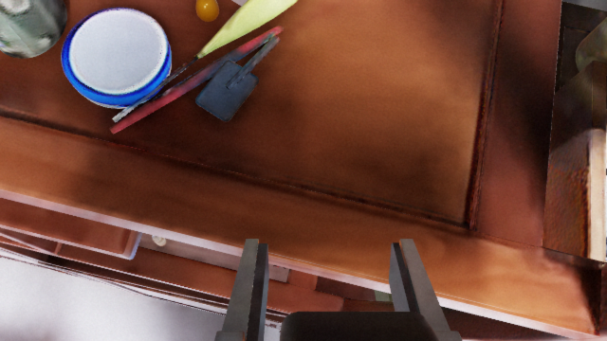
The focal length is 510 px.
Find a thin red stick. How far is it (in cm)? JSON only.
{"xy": [185, 87], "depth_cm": 22.7}
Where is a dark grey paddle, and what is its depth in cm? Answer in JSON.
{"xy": [219, 96], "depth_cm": 22.5}
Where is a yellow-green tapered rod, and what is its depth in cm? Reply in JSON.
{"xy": [237, 24], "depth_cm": 23.3}
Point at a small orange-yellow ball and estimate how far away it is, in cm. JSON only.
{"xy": [205, 8], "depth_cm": 23.3}
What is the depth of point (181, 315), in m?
1.44
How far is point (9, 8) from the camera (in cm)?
19.8
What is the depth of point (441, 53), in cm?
24.5
